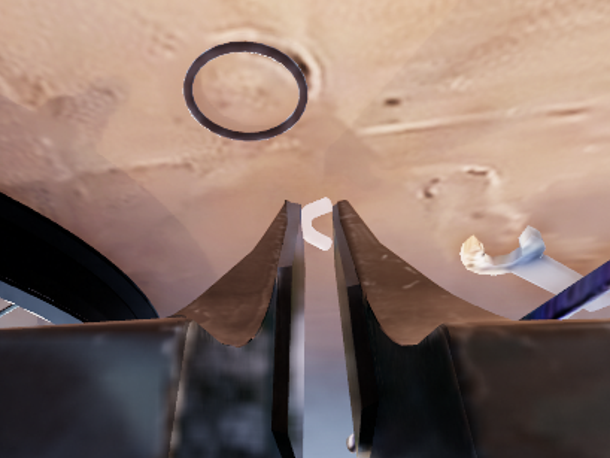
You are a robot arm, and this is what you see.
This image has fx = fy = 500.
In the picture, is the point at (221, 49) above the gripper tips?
yes
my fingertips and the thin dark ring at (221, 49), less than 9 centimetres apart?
yes
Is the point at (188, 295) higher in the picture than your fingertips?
no
